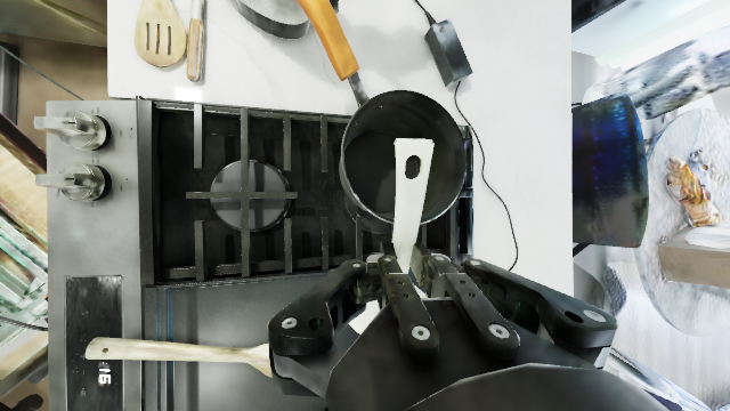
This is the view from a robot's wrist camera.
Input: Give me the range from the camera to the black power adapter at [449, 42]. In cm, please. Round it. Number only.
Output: 42
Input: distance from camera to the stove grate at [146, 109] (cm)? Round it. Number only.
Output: 29
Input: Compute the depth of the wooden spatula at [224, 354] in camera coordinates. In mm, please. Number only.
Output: 318
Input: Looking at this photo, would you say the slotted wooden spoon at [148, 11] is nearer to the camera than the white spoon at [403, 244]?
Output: No.
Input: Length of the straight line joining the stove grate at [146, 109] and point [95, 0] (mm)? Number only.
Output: 916
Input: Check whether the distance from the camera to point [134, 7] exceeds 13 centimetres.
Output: Yes.
